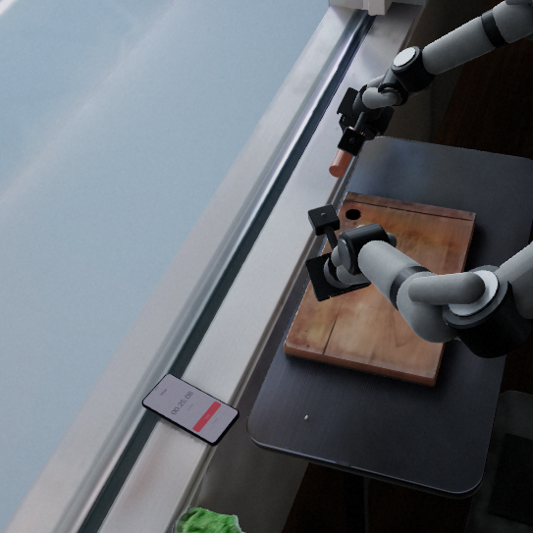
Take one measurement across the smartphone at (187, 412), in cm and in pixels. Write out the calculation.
True span ≈ 7.3 cm
Edges: (179, 427), (201, 390)
Span in the image = √((201 - 179)² + (427 - 390)²) = 43 px
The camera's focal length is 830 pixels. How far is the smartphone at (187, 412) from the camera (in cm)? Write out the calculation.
Depth = focal length · true span / span in the image = 830 · 7.3 / 43 = 140.9 cm
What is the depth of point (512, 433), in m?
1.848
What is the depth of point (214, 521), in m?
1.211
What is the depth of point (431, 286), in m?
0.928
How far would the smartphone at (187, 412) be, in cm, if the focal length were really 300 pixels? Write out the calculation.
Depth = focal length · true span / span in the image = 300 · 7.3 / 43 = 50.9 cm
